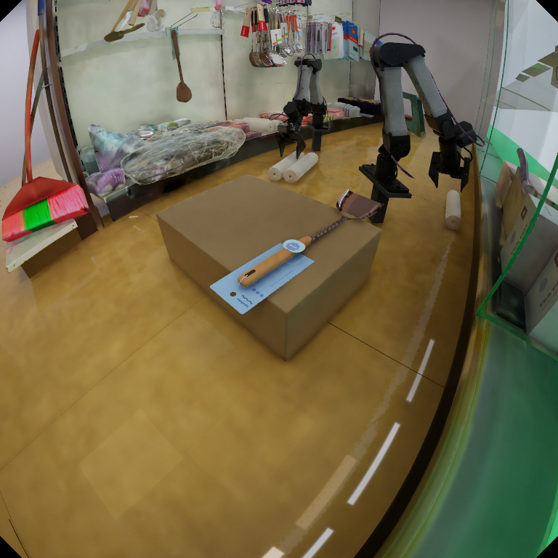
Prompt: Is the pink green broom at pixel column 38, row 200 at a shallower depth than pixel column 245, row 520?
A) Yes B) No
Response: B)

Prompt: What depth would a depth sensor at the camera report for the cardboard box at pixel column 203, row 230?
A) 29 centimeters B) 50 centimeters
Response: B)

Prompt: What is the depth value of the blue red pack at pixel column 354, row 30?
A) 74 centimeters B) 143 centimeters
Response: B)

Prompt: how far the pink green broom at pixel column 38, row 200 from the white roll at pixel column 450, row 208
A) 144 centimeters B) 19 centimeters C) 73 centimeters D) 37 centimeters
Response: A)

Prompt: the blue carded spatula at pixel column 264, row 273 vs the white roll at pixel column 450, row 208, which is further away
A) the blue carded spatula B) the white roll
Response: B)

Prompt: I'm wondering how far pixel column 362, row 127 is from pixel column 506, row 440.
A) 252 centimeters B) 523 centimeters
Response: A)

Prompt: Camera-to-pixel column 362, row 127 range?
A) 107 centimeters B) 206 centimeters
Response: B)

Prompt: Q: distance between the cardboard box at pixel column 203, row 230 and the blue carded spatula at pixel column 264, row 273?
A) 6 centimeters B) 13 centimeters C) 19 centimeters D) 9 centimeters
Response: C)

